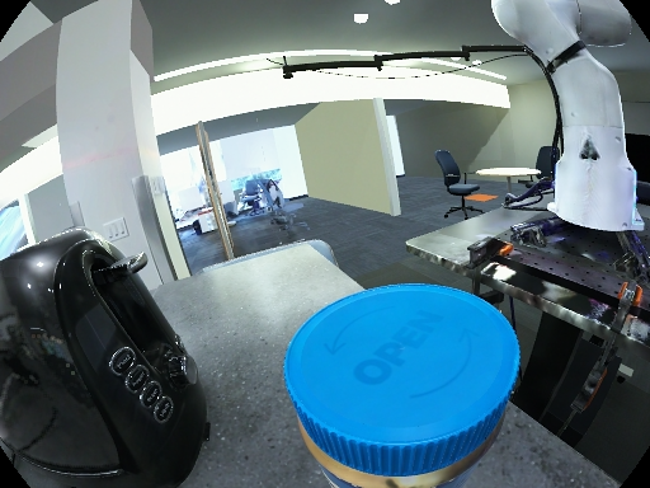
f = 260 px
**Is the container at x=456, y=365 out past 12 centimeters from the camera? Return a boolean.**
False

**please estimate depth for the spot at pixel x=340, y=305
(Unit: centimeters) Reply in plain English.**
Its depth is about 10.0 centimeters.

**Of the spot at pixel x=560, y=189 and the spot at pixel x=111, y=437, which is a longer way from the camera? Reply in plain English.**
The spot at pixel x=560, y=189 is farther.

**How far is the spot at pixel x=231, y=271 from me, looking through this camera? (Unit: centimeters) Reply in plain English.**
53.1 centimeters from the camera.

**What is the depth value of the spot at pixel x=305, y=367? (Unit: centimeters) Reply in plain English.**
About 7.0 centimeters.

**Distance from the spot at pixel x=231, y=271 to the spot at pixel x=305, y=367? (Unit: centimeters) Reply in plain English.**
My estimate is 50.0 centimeters.

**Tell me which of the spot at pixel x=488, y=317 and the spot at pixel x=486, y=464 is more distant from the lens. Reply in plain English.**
It's the spot at pixel x=486, y=464.

